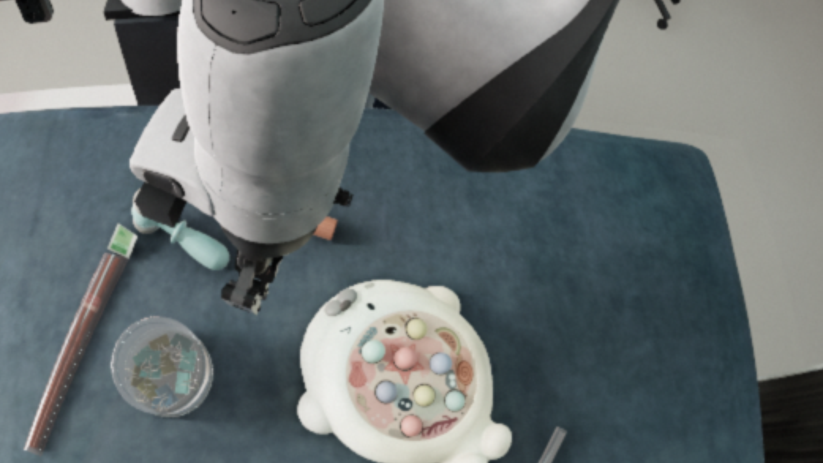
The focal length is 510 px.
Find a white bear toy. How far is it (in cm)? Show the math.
Location: (427, 380)
Opposite edges: (301, 344), (492, 396)
Span in pixels = √((492 − 301)² + (396 − 344)²) = 198 px
Real span ≈ 21.5 cm
Distance = focal length × real span ÷ span in pixels = 510 × 21.5 ÷ 198 = 55.4 cm
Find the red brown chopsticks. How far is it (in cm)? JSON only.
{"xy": [116, 264], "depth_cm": 53.8}
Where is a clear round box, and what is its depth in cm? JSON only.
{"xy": [165, 350], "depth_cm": 46.8}
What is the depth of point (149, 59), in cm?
74.5
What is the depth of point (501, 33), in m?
0.216
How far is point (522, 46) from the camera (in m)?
0.216
